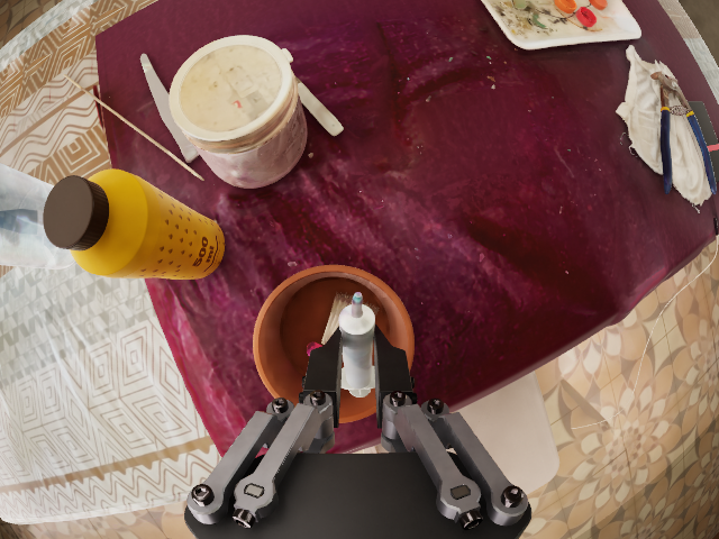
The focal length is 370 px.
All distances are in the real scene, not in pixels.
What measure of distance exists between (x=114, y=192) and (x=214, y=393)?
24.2 cm

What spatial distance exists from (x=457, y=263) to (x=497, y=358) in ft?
0.361

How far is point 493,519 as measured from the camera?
0.075m

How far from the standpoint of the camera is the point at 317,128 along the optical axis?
14.34 inches

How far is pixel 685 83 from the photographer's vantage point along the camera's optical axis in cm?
40.7

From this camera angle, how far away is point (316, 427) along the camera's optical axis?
11.4 centimetres

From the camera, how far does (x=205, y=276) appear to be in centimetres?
34.0

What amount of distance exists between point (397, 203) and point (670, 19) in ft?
2.290

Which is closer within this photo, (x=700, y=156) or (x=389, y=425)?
(x=389, y=425)

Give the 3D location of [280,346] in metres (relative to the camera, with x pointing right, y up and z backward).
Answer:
(-0.074, -0.072, -0.336)

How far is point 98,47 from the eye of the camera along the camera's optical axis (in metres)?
0.352

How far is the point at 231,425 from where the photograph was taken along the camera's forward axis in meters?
0.346

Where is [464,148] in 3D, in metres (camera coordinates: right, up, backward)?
(0.112, 0.129, -0.373)

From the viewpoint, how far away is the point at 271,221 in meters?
0.350

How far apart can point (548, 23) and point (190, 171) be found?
0.497 m

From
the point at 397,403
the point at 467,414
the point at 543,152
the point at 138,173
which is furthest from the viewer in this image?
the point at 467,414

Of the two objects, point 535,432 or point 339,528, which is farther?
point 535,432
